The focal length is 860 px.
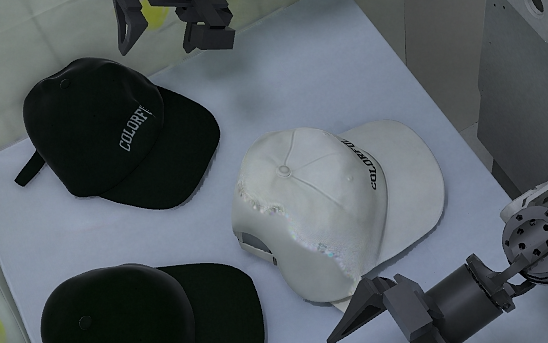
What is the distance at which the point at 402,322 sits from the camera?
2.361 ft

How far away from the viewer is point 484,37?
1105 mm

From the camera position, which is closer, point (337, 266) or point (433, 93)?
point (337, 266)

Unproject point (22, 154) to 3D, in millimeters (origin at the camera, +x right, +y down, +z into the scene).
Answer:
(-350, -24, 1199)

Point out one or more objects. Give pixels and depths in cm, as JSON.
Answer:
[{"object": "plain black cap", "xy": [154, 326], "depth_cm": 93.3}, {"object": "white cap", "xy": [310, 217], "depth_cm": 91.8}]

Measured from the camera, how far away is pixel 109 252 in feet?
3.623

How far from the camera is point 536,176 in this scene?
117.6cm

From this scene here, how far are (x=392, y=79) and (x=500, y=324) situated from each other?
0.365m

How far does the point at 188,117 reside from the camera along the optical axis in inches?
46.13

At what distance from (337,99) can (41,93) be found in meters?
0.392

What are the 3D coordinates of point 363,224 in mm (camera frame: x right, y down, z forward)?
(100, 59, 958)

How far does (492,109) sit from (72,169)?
579 millimetres

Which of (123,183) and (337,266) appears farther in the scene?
(123,183)

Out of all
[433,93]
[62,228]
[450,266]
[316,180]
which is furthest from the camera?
[433,93]

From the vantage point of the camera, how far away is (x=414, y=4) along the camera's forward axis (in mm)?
2149

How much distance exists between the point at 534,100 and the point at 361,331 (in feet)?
1.172

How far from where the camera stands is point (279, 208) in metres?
0.913

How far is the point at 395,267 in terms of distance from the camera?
1034mm
